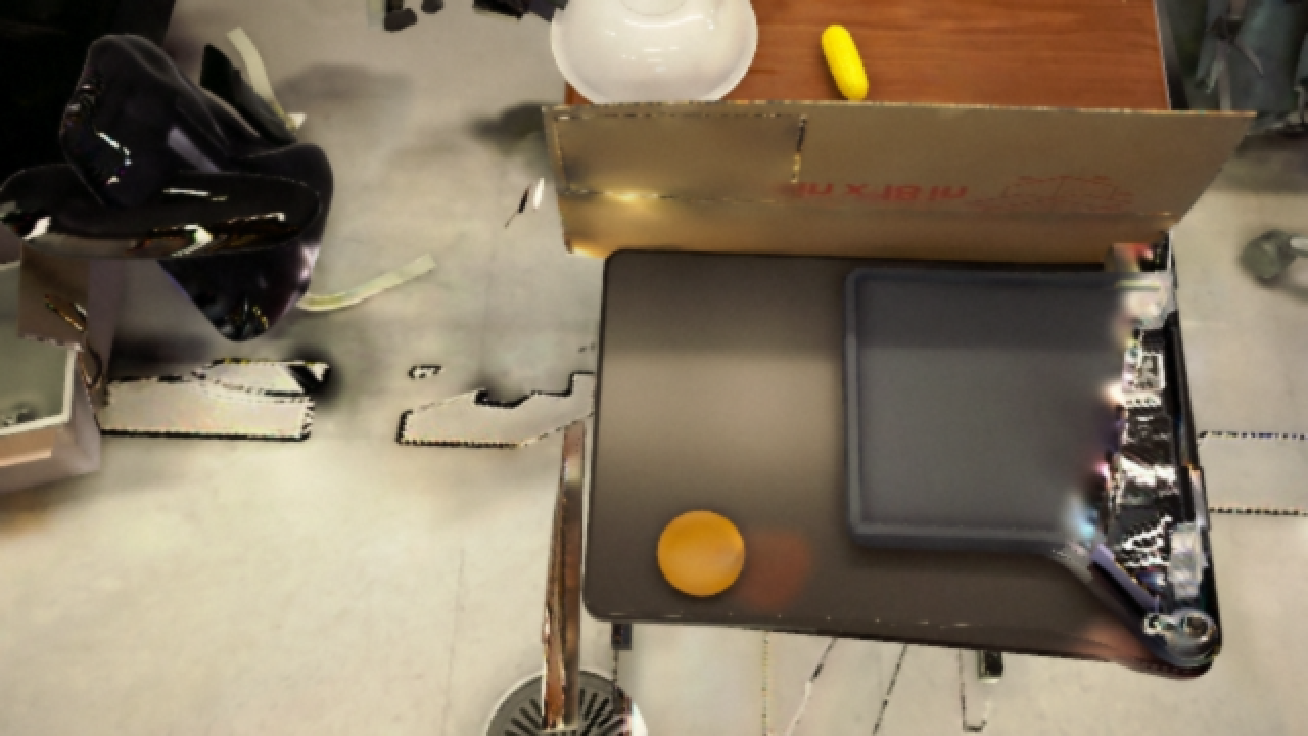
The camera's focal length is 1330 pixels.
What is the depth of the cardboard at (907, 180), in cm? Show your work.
Actual span ≈ 60.1 cm
Edges: (554, 177), (1211, 183)
Span in pixels = √((1211 - 554)² + (183 - 177)²) = 657 px
Distance from the camera = focal length × actual span / span in pixels = 1330 × 60.1 / 657 = 121.7 cm
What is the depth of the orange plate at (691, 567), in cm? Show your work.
Actual span ≈ 7.8 cm
Edges: (658, 553), (743, 553)
Span in pixels = 743 - 658 = 85 px
Distance from the camera = focal length × actual span / span in pixels = 1330 × 7.8 / 85 = 122.0 cm
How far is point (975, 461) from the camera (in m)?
1.241
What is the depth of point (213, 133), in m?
1.890
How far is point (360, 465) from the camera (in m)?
1.980
